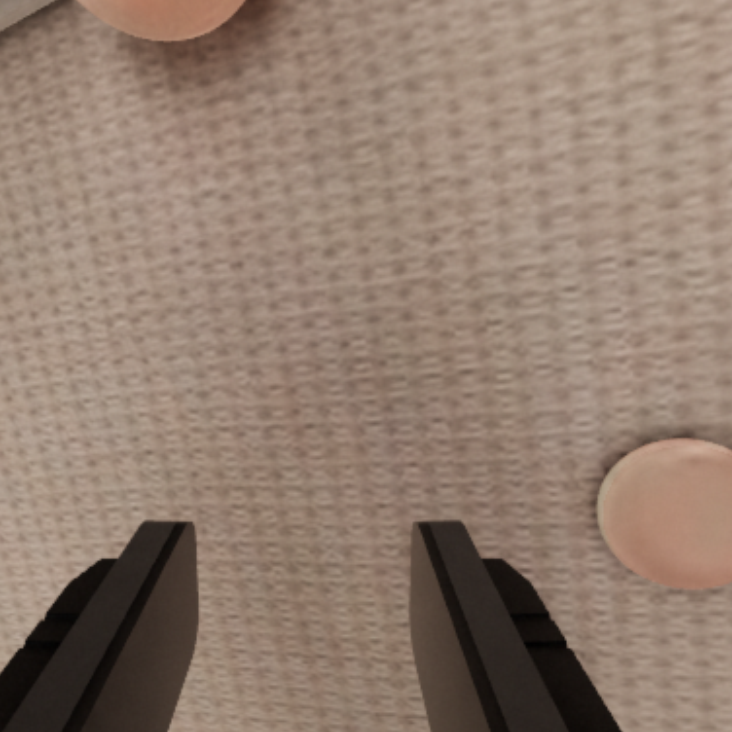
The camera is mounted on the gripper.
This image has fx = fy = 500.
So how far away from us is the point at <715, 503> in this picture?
The z-distance from the camera to the point at <715, 503> is 0.168 metres.
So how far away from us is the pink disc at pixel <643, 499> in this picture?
The z-distance from the camera to the pink disc at pixel <643, 499> is 0.170 metres.
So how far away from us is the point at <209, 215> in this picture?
The z-distance from the camera to the point at <209, 215> is 0.166 metres.
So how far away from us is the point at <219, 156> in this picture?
The z-distance from the camera to the point at <219, 156> is 0.160 metres.
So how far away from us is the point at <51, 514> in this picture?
The z-distance from the camera to the point at <51, 514> is 0.215 metres.
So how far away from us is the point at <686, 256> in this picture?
The z-distance from the camera to the point at <686, 256> is 0.152 metres.
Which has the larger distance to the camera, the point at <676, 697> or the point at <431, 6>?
Between the point at <676, 697> and the point at <431, 6>, the more distant from the lens is the point at <676, 697>.
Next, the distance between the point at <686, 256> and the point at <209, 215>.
Measured point to point, the point at <686, 256> and the point at <209, 215> are 0.153 metres apart.
